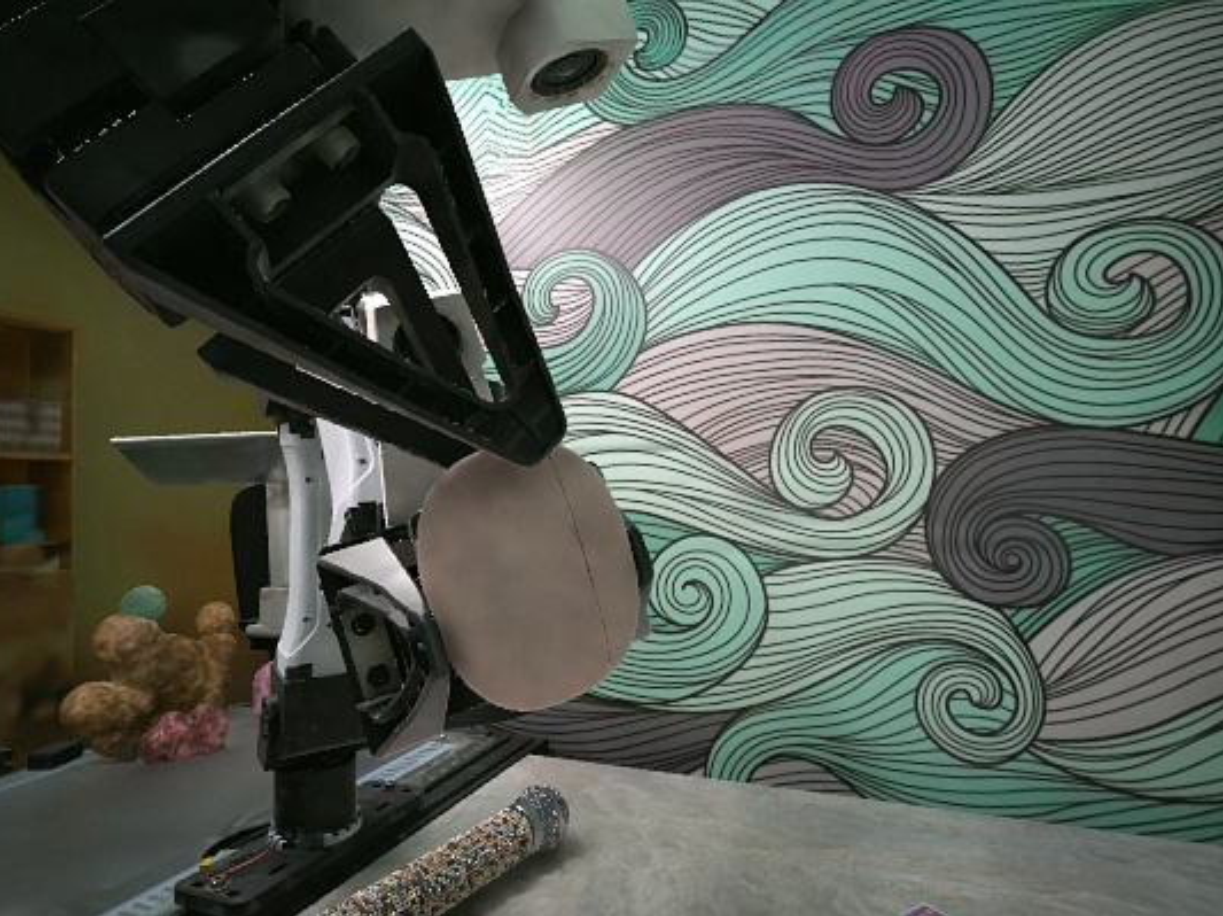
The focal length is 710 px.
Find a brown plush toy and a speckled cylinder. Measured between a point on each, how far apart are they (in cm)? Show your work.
Brown plush toy: pixel (147, 660), depth: about 83.1 cm
Speckled cylinder: pixel (450, 862), depth: about 49.9 cm
Difference across the image: about 44.4 cm
Depth difference = 83.1 - 49.9 = 33.2 cm
Straight-line distance = sqrt(difference across the image^2 + depth difference^2) = sqrt(44.4^2 + 33.2^2) = 55.4 cm
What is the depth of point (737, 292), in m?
0.795
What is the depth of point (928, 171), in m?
0.726
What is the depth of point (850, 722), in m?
0.735
